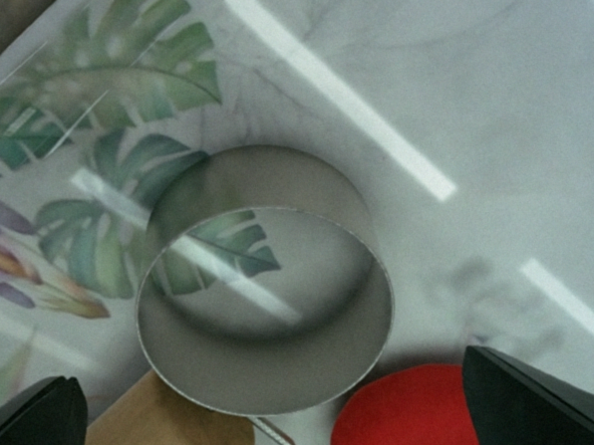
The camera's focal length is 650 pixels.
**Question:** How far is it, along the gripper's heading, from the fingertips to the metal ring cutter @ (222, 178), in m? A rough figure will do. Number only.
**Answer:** 0.05

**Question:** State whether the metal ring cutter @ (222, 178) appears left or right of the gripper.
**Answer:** left

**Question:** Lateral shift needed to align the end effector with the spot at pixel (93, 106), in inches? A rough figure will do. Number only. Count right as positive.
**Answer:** -2

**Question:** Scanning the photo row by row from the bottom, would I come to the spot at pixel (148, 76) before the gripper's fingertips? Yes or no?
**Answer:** No

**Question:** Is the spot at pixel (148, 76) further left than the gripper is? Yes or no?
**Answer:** Yes

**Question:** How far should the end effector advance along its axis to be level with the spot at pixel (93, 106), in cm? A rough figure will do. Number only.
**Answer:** 7

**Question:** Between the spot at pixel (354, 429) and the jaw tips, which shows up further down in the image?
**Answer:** The spot at pixel (354, 429)

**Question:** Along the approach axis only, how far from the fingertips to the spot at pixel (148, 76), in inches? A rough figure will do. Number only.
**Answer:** 3

